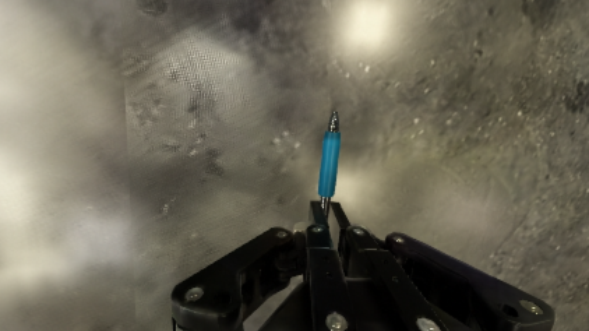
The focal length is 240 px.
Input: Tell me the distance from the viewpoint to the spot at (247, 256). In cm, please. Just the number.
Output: 9.8
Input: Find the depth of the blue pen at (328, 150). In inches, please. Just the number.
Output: 5.9
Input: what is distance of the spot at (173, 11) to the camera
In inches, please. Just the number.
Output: 5.8
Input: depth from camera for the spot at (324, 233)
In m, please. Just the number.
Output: 0.118
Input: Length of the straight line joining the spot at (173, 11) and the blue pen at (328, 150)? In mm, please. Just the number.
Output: 128
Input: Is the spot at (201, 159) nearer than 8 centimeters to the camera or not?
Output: no
